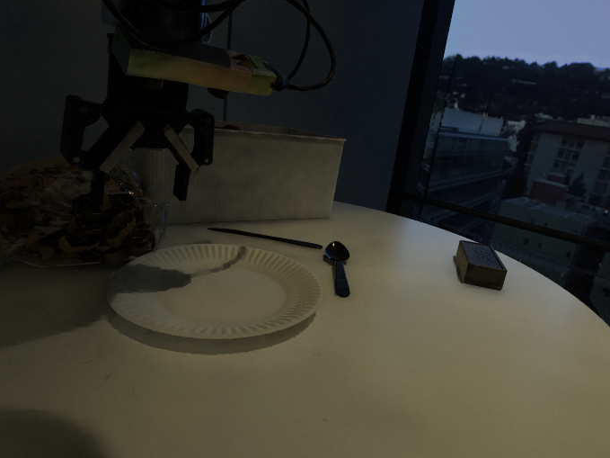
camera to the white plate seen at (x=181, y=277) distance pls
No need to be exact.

46 centimeters

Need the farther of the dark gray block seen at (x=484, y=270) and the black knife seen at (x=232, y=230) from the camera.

The black knife

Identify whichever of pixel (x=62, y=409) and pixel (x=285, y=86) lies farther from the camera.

Pixel (x=285, y=86)

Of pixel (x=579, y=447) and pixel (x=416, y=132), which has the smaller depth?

Pixel (x=579, y=447)

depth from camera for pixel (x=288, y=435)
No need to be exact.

25 centimeters

